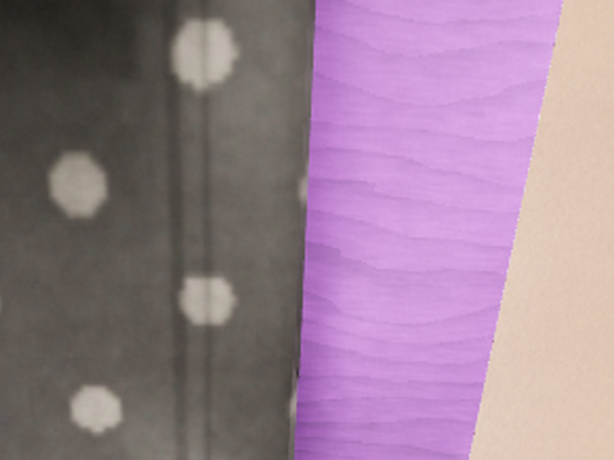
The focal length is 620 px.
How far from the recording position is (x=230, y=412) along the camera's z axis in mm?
100

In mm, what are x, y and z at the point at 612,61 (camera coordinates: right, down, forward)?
(90, -50, 200)

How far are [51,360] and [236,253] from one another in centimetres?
3.4

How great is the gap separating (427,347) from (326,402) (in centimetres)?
1.9

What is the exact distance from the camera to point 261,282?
0.307 feet

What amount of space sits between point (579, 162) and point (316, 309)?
0.459 feet

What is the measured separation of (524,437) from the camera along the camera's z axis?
0.792 feet

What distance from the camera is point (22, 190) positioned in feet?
0.277

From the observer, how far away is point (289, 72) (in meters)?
0.084

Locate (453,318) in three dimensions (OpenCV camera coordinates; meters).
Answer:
(0.023, 0.015, 0.105)

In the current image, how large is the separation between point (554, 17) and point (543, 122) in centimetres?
11.8

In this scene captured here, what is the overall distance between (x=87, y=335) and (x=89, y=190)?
0.077ft

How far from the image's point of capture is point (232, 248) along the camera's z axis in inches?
3.59

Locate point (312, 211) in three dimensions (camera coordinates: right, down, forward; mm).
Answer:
(0, -3, 96)

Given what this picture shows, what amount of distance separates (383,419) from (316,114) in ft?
0.178

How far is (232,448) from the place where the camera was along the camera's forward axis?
10.2cm

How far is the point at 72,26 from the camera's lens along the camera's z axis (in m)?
0.079

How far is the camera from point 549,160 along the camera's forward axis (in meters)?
0.207
